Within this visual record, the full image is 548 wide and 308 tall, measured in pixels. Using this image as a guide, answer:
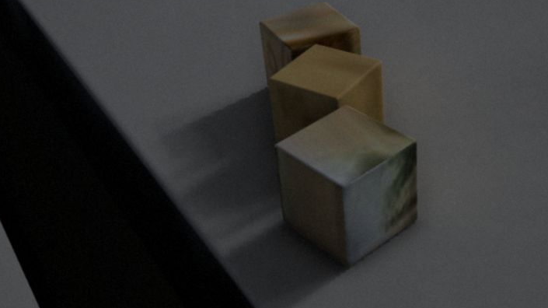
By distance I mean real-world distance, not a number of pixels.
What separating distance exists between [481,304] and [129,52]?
217 millimetres

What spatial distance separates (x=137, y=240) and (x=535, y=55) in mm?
1379

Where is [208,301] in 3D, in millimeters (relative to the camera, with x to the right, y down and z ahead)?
(-24, 54, 291)

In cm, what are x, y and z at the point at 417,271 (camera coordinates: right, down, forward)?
(4.3, 3.5, 23.8)

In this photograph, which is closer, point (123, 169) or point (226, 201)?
point (226, 201)

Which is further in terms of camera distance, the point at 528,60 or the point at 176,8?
the point at 176,8

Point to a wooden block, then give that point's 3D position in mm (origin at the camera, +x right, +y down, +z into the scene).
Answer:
[347, 173], at (21, 6, 229)

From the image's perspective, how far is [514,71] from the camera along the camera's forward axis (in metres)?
0.32

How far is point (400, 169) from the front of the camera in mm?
239

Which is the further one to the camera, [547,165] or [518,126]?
[518,126]

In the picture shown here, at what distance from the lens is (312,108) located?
0.899 feet

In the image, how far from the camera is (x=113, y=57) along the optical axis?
0.37 m

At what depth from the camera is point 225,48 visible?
0.37 metres

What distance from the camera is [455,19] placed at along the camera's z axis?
36.6cm

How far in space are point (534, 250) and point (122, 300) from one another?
1.33 meters

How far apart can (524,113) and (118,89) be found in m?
0.17

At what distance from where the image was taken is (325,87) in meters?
0.27

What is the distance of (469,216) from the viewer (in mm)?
255
